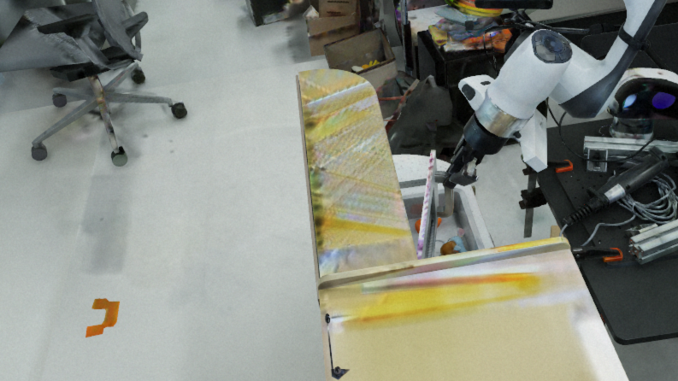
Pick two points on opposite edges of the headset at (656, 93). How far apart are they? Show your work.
Actual size ≈ 11.4 cm
Edge pixels: (655, 119), (657, 68)
Size in pixels = √((657 - 655)² + (119 - 68)²) = 51 px
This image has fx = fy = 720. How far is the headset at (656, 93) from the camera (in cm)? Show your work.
Distance from the camera = focal length · actual size / size in pixels = 720 · 11.4 / 51 = 160.9 cm
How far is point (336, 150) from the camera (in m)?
1.381
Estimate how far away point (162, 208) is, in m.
2.799
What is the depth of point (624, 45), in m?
1.139
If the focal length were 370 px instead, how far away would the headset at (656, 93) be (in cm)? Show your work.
Distance from the camera = focal length · actual size / size in pixels = 370 · 11.4 / 51 = 82.7 cm
